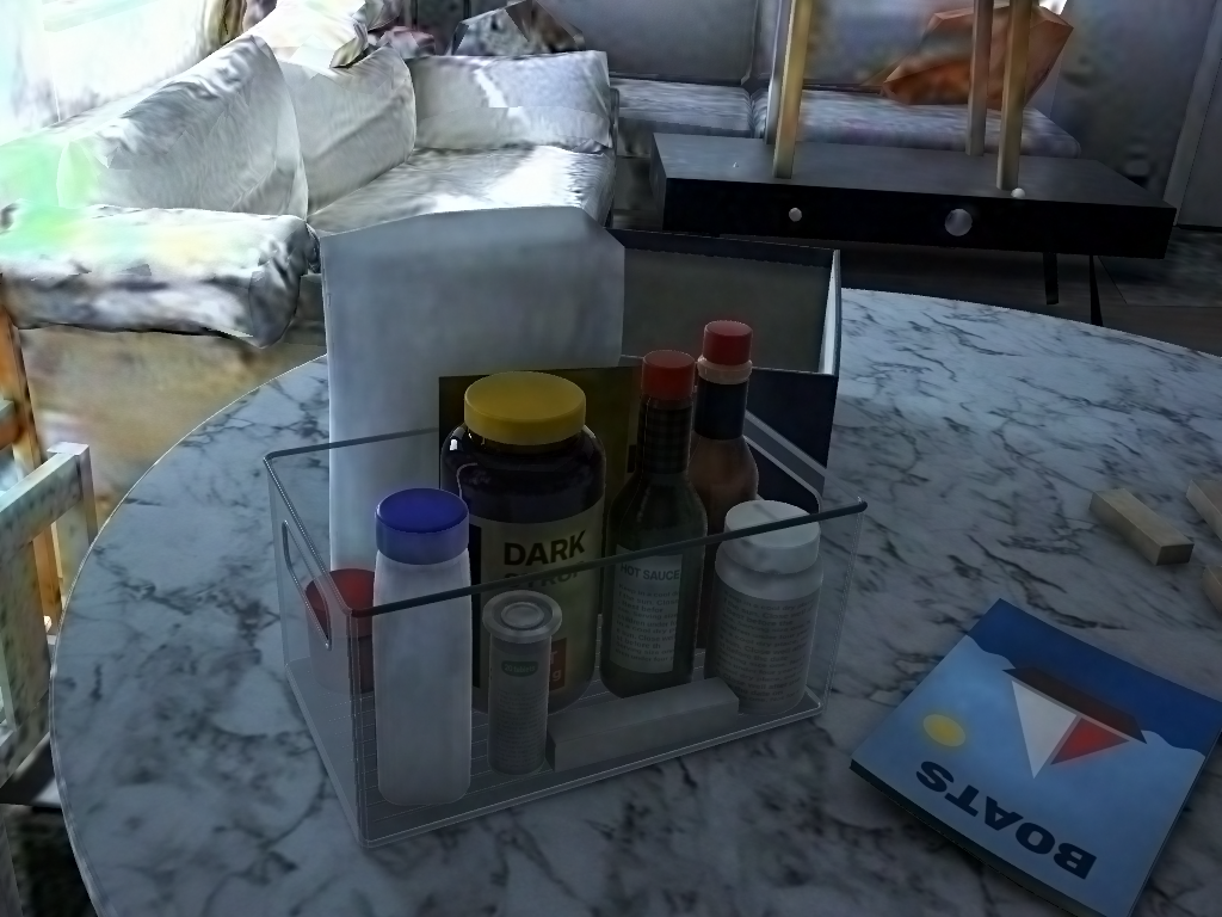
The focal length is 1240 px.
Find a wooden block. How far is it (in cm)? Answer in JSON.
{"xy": [1104, 505], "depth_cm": 83.7}
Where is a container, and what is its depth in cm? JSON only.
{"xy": [522, 717], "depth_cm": 53.8}
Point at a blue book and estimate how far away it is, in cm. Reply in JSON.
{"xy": [1032, 755], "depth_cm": 59.9}
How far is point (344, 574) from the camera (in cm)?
62.7
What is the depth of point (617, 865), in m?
0.54
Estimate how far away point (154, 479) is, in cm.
81.9
